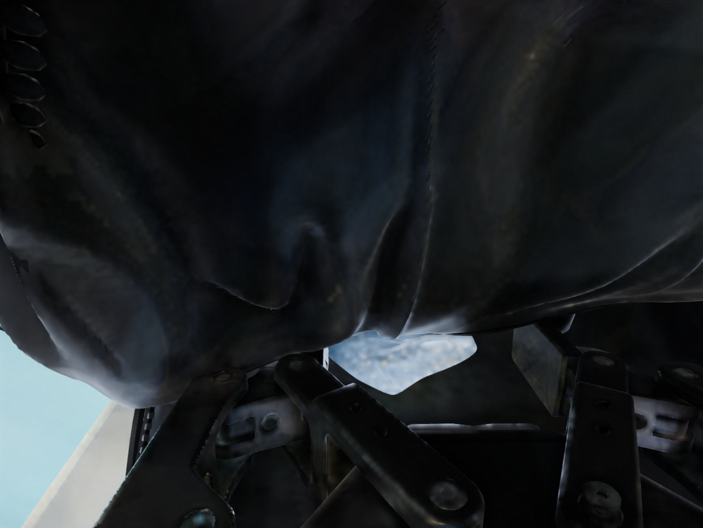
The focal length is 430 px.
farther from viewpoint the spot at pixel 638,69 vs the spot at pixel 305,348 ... The spot at pixel 305,348
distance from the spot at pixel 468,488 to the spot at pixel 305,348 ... 2.5 in
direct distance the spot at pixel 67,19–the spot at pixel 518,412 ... 9.2 in
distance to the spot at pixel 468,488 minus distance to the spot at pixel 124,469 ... -6.8 in
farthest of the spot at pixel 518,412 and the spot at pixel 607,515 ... The spot at pixel 518,412
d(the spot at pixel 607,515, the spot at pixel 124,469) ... 10.0 in
